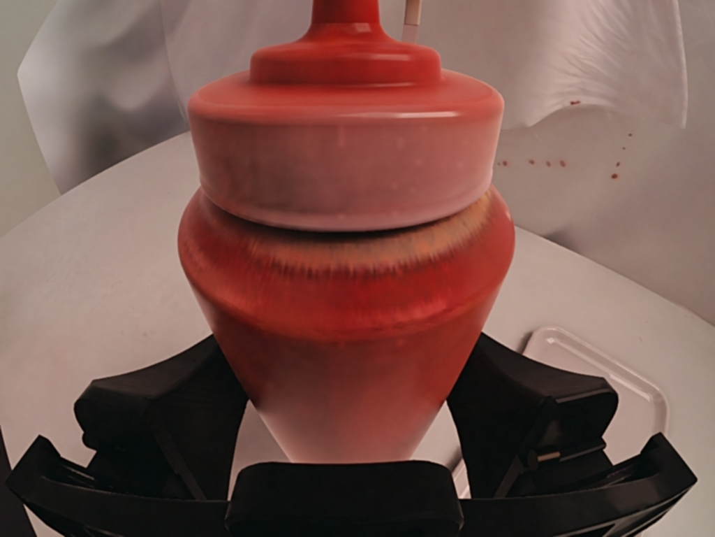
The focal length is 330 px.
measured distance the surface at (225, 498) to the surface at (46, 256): 62.7 cm
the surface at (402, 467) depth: 2.5 cm
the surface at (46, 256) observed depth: 39.9 cm
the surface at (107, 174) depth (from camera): 64.4 cm
